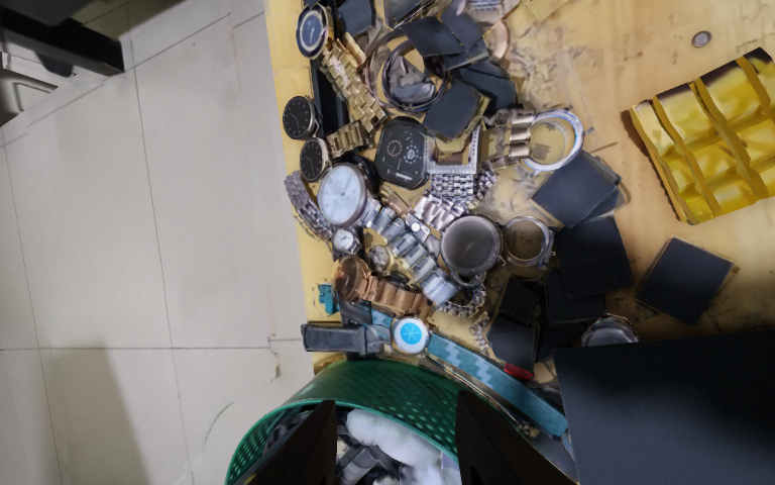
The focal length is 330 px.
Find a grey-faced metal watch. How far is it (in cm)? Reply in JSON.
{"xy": [462, 245], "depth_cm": 22.9}
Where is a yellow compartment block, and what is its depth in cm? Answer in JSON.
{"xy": [709, 143], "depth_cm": 16.7}
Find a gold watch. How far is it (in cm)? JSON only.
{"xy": [362, 100], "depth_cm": 24.6}
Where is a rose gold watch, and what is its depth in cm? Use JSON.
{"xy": [361, 284], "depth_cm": 24.9}
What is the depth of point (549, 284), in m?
0.217
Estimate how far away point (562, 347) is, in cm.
21.8
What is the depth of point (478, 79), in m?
0.221
